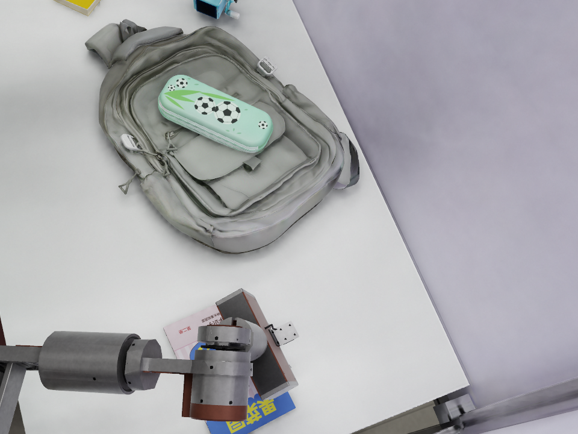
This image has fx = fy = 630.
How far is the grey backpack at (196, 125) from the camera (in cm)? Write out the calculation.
Physical size ~ 51.5 cm
Opposite edges: (100, 29), (294, 223)
Apparent size = sqrt((294 - 100)**2 + (223 - 29)**2) = 274 px
Depth = focal length * physical size / apparent size = 630 * 51.5 / 274 = 118.4 cm
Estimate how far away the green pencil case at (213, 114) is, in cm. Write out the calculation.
Physical size ~ 20.9 cm
Opposite edges: (162, 90), (268, 139)
Apparent size = sqrt((268 - 162)**2 + (139 - 90)**2) = 117 px
Depth = focal length * physical size / apparent size = 630 * 20.9 / 117 = 112.5 cm
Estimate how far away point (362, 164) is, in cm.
123.6
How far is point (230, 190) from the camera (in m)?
1.10
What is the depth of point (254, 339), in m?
0.79
